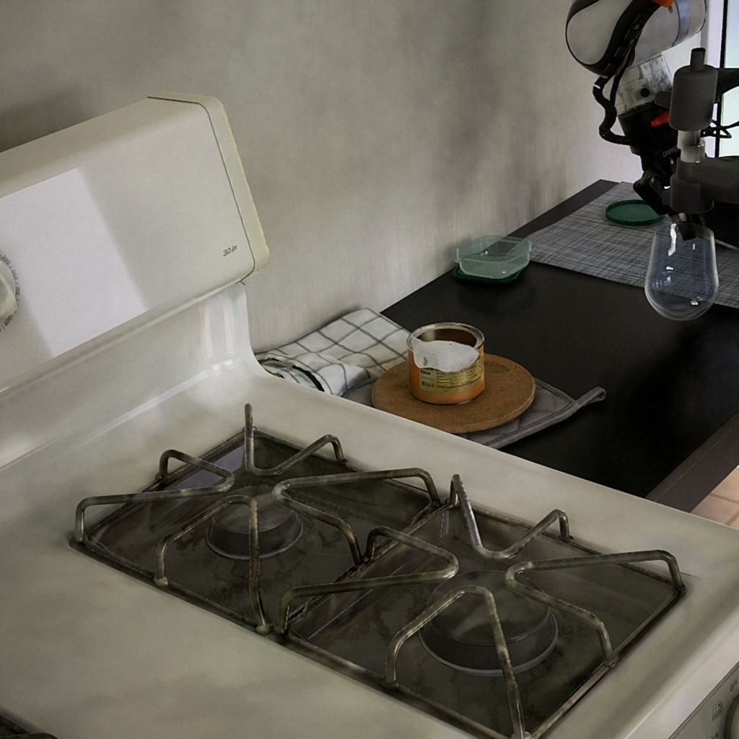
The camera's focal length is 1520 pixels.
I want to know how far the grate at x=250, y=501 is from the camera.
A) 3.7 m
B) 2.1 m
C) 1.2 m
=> C) 1.2 m
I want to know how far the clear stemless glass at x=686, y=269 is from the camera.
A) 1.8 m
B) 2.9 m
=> A) 1.8 m
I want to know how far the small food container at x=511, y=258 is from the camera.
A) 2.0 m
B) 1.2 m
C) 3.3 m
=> A) 2.0 m
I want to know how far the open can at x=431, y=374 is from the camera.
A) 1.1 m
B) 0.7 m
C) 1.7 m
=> C) 1.7 m
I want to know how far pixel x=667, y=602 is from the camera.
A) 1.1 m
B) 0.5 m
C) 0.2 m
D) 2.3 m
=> A) 1.1 m
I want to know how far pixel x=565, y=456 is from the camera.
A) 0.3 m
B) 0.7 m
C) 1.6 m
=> C) 1.6 m
